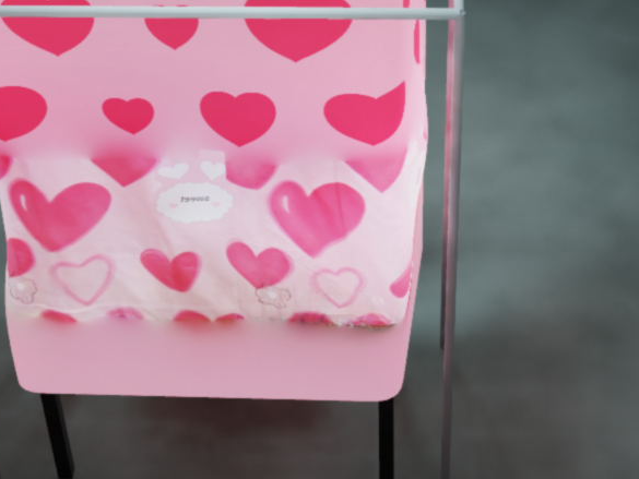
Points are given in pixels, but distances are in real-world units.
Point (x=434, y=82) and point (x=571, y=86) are forty-eight centimetres apart.
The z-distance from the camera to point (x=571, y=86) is six hundred fifteen centimetres.
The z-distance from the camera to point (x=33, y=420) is five hundred fourteen centimetres.
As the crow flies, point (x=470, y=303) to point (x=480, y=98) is ninety-nine centimetres.
